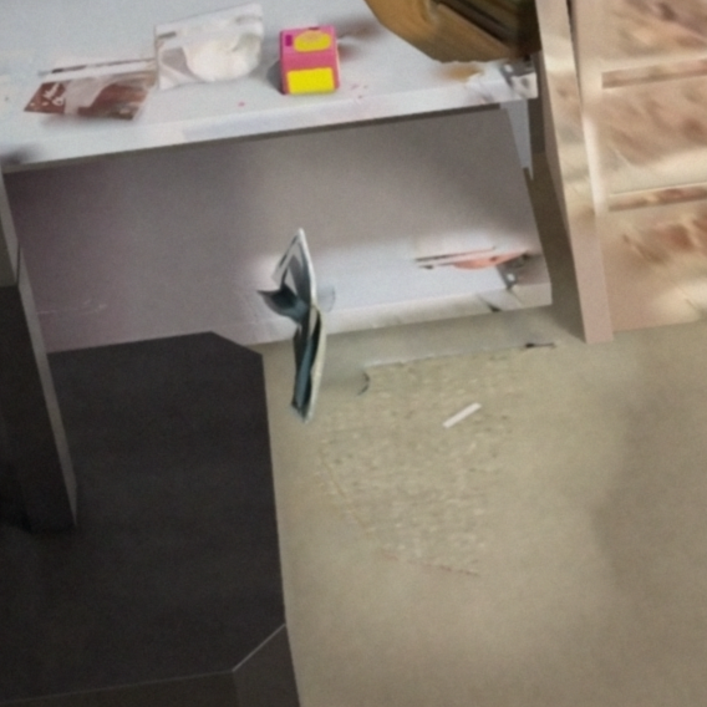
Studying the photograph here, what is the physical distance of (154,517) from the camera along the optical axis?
2.89 meters

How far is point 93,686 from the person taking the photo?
2.69 meters

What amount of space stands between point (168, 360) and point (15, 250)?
451 millimetres

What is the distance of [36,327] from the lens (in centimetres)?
277.8

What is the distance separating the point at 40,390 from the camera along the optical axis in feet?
9.06

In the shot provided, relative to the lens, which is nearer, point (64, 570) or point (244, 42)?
point (64, 570)

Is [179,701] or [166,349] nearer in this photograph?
[179,701]

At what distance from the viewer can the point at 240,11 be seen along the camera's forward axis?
3.26 meters

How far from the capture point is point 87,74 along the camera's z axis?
10.854ft

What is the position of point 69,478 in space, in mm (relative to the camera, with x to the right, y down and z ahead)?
(-327, 144, 2887)

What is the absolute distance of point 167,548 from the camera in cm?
284.6

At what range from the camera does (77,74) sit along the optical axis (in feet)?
10.86

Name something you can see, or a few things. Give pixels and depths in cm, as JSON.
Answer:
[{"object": "crumpled dark teal strip", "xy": [311, 331], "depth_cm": 336.8}, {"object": "flat brownish-red rectangle", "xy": [98, 91], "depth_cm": 327.1}, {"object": "white plastic bag", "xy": [237, 29], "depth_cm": 326.1}]

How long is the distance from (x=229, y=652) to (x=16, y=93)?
3.064 ft

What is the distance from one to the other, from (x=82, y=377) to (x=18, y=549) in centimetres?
31.1

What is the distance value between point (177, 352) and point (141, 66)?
42.2cm

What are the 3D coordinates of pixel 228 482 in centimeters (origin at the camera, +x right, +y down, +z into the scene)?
(-14.6, 15.0, 292.5)
